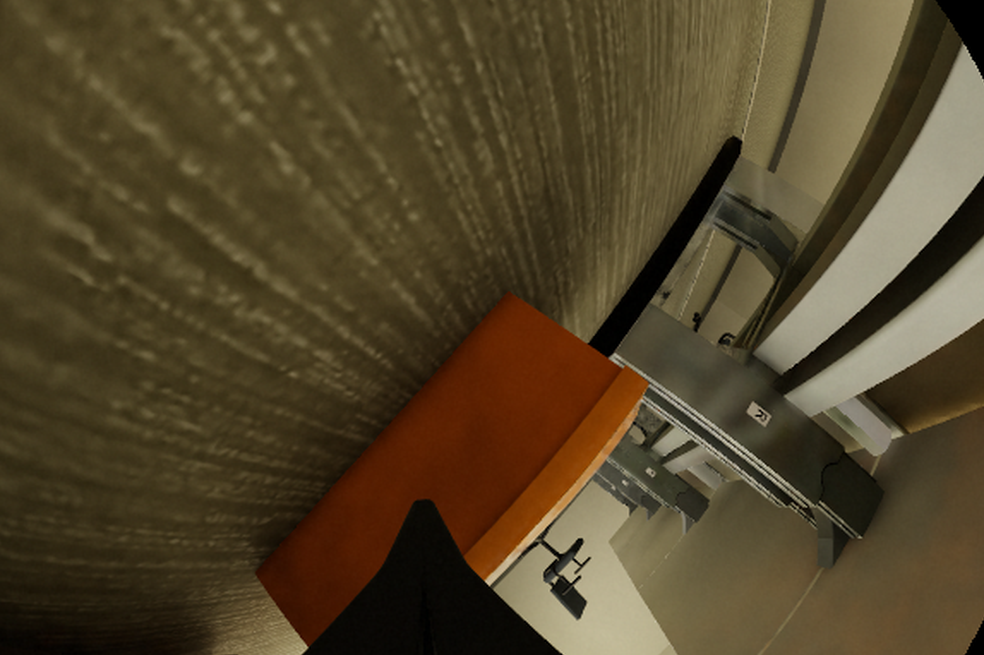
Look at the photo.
Could you tell me the side and height adjustment to line the gripper up with the spot at pixel (60, 239)? No need to be exact. Answer: Left: 0.14 m and up: 0.08 m
If I wanted my jaws lined up with the orange box lid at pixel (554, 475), how far would I slide sideways? No need to be exact. Answer: Right: 0.10 m
Question for the scene: gripper goes 0.09 m ahead in its facing direction — is the orange box lid still beyond it? Answer: Yes
